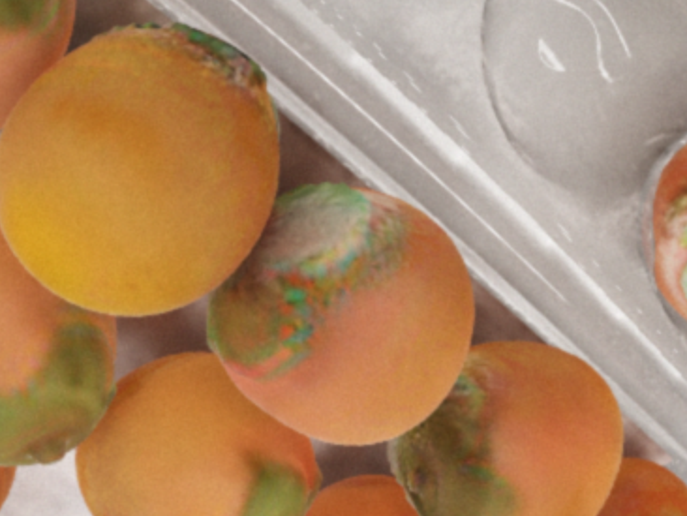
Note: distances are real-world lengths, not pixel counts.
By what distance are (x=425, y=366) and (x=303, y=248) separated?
0.94 inches

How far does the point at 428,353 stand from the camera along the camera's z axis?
0.094 meters

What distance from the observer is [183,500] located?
0.324ft

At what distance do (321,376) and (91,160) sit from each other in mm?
42

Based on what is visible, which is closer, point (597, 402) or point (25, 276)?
point (25, 276)

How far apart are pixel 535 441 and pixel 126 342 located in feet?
0.265

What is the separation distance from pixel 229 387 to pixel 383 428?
0.029m

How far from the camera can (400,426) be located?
0.100 meters

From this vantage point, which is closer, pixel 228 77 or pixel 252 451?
pixel 228 77

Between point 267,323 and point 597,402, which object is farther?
point 597,402

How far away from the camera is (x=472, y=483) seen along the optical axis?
4.13 inches

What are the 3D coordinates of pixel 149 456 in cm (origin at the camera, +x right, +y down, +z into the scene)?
(-3.1, 3.1, 10.1)

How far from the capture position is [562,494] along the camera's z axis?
106 mm

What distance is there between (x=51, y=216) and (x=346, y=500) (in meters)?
0.084

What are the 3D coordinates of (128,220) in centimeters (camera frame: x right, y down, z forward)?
(-2.5, -0.4, 7.7)

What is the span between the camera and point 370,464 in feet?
0.489

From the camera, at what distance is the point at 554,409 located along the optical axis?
109 mm

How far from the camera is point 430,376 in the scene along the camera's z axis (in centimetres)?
9.6

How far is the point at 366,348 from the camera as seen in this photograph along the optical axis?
0.298ft

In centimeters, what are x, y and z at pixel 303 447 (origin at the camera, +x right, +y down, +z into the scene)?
(-0.7, 3.3, 11.4)

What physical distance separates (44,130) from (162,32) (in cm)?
2.1
